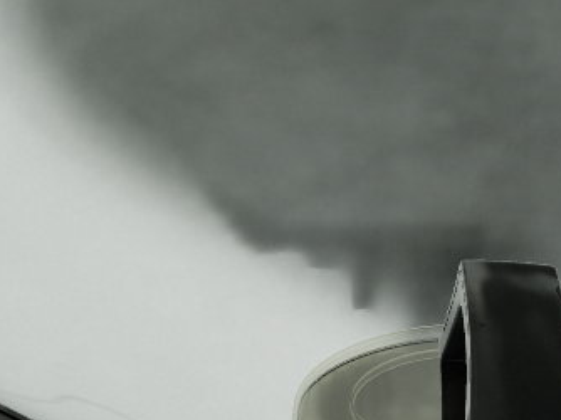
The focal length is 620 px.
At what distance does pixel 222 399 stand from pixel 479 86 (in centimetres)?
17.6

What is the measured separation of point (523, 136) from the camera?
0.15 meters

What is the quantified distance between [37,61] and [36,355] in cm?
14.8

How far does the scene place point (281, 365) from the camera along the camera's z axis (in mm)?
232

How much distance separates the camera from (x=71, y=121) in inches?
6.36

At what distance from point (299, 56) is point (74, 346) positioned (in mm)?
161

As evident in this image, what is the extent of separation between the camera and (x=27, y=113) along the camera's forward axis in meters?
0.16

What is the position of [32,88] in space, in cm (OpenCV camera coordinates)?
(-6.6, -3.3, 15.5)

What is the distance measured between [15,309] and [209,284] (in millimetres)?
86

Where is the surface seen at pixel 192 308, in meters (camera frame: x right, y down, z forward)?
(-0.031, 0.034, 0.213)

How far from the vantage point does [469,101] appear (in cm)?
14.3

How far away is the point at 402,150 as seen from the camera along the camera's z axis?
0.16 metres

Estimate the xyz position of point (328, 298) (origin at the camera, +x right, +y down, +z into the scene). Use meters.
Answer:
(0.016, 0.029, 0.201)

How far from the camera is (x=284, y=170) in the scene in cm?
16.6

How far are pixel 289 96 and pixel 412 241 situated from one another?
6.0cm

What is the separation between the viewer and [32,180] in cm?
17.8

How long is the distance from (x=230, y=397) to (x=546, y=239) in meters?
0.15

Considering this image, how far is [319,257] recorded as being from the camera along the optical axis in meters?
0.19
